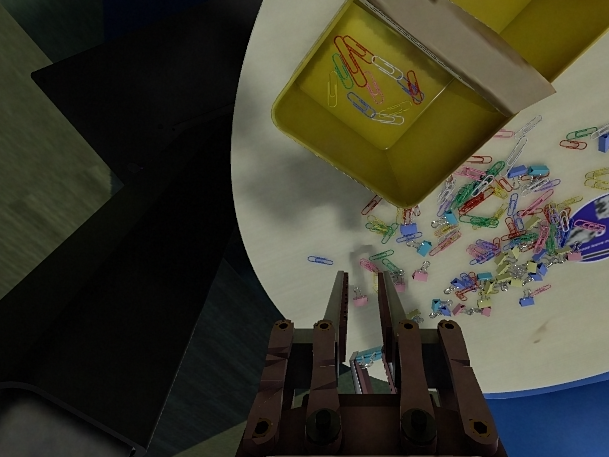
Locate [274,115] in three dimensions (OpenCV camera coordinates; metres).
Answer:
(-0.016, -0.074, 0.185)

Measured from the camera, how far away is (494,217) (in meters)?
0.339

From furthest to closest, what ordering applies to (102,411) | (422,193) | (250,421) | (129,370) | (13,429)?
(129,370) > (102,411) > (13,429) > (422,193) > (250,421)

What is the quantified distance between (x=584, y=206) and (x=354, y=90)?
0.327 m

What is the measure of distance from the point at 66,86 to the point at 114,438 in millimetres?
699

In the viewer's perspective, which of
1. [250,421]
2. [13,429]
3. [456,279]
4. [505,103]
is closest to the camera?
[250,421]

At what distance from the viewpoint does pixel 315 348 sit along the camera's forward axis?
13.7cm

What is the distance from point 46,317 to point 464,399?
33.0 cm

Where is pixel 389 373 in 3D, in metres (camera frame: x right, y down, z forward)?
(0.067, 0.098, 0.239)

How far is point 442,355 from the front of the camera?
0.139m

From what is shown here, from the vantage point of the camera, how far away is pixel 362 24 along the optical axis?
221 mm

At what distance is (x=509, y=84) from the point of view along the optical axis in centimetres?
14.5

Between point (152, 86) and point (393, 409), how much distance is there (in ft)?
2.529

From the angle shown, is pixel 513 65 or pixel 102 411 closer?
pixel 513 65

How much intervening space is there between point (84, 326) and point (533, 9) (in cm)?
45.2

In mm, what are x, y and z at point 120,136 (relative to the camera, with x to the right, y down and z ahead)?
(-412, -235, 767)

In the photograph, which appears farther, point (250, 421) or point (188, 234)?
point (188, 234)

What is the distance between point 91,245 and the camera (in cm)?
39.8

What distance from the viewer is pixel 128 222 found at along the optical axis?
408 mm

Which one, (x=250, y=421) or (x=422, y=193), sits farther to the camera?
(x=422, y=193)

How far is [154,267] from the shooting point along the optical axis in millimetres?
389

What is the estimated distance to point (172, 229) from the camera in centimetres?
42.7

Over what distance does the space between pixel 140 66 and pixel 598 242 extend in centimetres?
87.8
